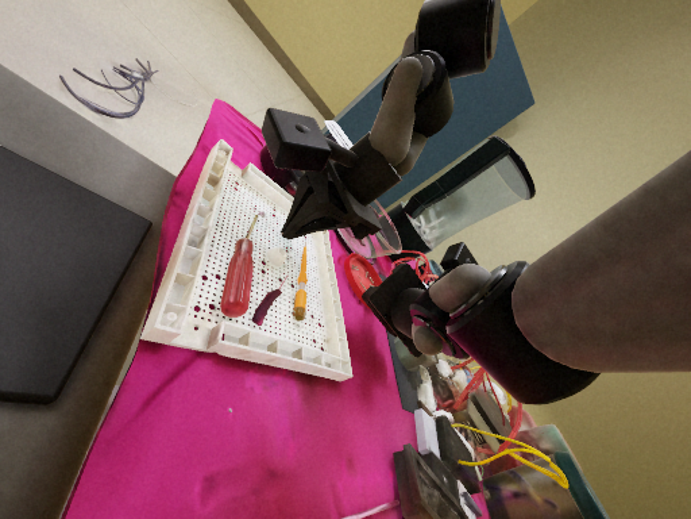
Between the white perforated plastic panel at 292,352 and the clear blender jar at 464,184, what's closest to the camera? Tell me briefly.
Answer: The white perforated plastic panel is the nearer one.
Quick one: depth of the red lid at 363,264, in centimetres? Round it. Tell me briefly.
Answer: 48 cm, roughly.
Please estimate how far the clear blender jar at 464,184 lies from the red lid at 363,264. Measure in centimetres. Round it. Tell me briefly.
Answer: approx 30 cm
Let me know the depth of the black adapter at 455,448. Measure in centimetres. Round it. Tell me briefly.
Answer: Roughly 33 cm.
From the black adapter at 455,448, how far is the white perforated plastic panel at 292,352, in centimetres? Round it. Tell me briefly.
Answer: I get 26 cm.
